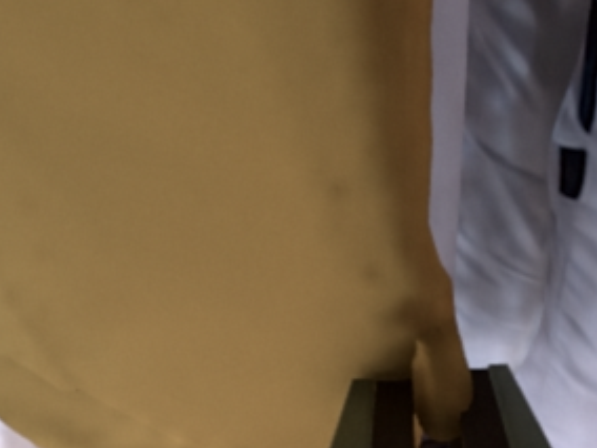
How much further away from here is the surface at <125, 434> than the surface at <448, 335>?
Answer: About 154 mm.
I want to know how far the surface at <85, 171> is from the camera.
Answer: About 69 mm.
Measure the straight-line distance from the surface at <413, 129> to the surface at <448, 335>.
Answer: About 44 mm.
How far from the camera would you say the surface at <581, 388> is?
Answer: About 363 mm.
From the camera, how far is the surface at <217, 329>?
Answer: About 92 mm.
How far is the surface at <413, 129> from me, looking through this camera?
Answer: About 56 mm.
